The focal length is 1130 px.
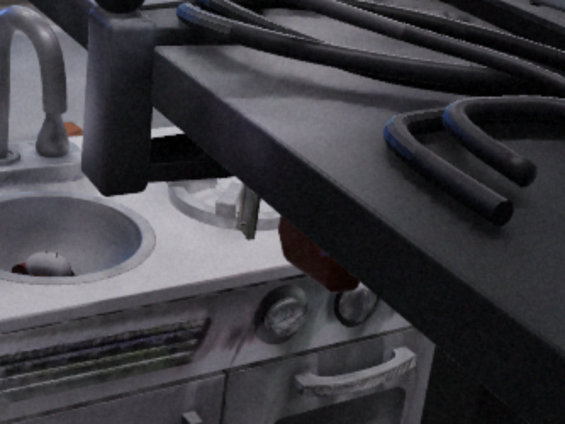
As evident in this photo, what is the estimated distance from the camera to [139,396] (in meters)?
0.900

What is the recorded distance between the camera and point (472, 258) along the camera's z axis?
0.267 m

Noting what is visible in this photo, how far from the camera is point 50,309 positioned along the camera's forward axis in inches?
32.23

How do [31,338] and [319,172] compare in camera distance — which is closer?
[319,172]

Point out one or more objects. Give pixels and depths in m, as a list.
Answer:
- toy tap spout [60, 99]: 0.911 m
- toy sink basin [89, 221]: 0.991 m

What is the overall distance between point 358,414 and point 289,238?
1.508 feet

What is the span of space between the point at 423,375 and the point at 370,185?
2.631 ft

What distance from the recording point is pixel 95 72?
0.393 meters

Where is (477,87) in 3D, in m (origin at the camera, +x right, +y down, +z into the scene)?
(0.062, -0.040, 0.356)

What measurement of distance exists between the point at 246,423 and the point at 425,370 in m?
0.195

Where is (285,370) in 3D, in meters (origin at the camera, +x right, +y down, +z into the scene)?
(0.003, 0.135, 0.976)

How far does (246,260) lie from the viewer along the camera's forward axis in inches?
36.22

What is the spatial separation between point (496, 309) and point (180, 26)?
0.600 feet

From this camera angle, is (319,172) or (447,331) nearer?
(447,331)

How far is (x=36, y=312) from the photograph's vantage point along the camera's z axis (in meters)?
0.813

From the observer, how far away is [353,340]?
1013 mm

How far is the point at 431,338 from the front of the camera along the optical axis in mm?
270
